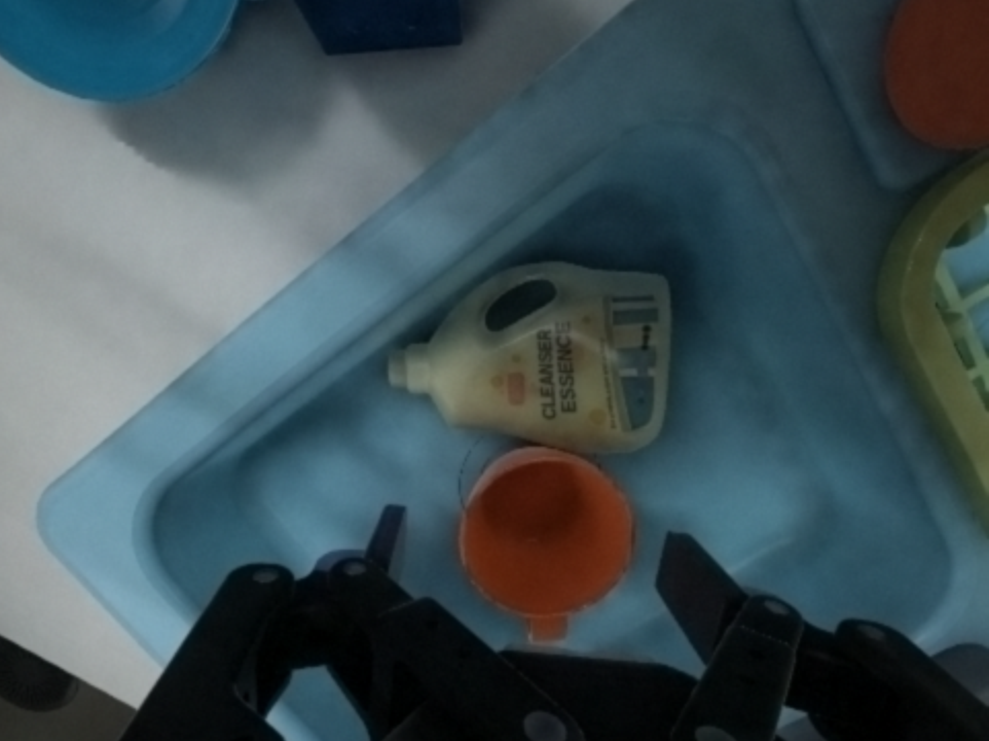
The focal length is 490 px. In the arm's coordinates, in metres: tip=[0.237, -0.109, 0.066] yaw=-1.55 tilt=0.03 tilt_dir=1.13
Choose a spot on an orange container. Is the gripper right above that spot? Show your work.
Orange container: pixel (545, 521)
Where the gripper would land: (521, 495)
Gap right in the image ≈ 0.011 m
Gap up in the image ≈ -0.010 m
Image right, in the arm's axes = (cos(yaw), sin(yaw)) = (cos(-1.55), sin(-1.55)) = (0.021, -1.000)
Image up, in the arm's axes = (-sin(yaw), cos(yaw)) = (1.000, 0.021)
Move = gap right × image right + gap up × image up = 0.011 × (0.021, -1.000) + (-0.010) × (1.000, 0.021) = (-0.010, -0.011) m
New position = tip + move = (0.237, -0.109) + (-0.010, -0.011) = (0.227, -0.120) m
Distance to move = √((-0.010)² + (-0.011)²) = 0.015 m
Lined up (within 0.02 m)? 0.015 < 0.02, so yes
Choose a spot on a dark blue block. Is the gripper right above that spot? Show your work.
Dark blue block: pixel (340, 25)
Where the gripper would land: (521, 495)
Gap right in the image ≈ -0.086 m
Gap up in the image ≈ 0.164 m
Image right, in the arm's axes = (cos(yaw), sin(yaw)) = (cos(-1.55), sin(-1.55)) = (0.021, -1.000)
Image up, in the arm's axes = (-sin(yaw), cos(yaw)) = (1.000, 0.021)
Move = gap right × image right + gap up × image up = -0.086 × (0.021, -1.000) + 0.164 × (1.000, 0.021) = (0.162, 0.089) m
New position = tip + move = (0.237, -0.109) + (0.162, 0.089) = (0.399, -0.020) m
Distance to move = √(0.162² + 0.089²) = 0.185 m
Lined up (within 0.02 m)? 0.185 ≥ 0.02, so no
